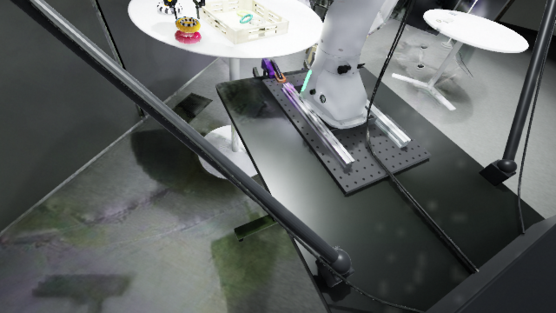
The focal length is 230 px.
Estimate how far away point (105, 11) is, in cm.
143.3
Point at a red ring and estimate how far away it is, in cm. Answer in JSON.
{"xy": [181, 35], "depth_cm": 85.9}
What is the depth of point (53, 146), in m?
1.430
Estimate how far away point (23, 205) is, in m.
1.395
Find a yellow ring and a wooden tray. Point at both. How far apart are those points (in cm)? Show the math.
Yellow ring: pixel (181, 28), depth ≈ 85.9 cm
Wooden tray: pixel (228, 18), depth ≈ 105.9 cm
Offset in the image plane ≈ 20.1 cm
Depth offset = 105.9 − 85.9 = 20.0 cm
Distance = √(offset in the image plane² + depth offset²) = √(20.1² + 20.0²) = 28.4 cm
